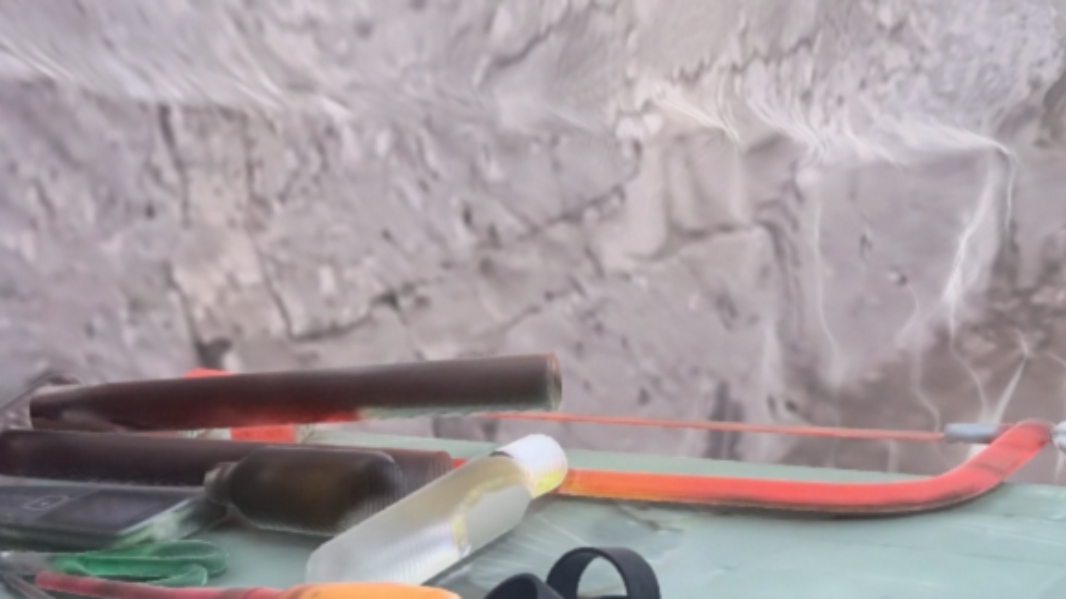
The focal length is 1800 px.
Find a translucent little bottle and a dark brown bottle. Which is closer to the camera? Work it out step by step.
Translucent little bottle: at (401, 537), depth ≈ 60.1 cm
Dark brown bottle: at (279, 487), depth ≈ 68.4 cm
Depths: 60.1 < 68.4
Answer: translucent little bottle
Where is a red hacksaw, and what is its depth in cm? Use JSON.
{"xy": [950, 487], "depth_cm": 61.1}
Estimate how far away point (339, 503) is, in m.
0.666
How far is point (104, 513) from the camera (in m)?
0.723
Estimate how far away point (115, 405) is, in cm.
78.3
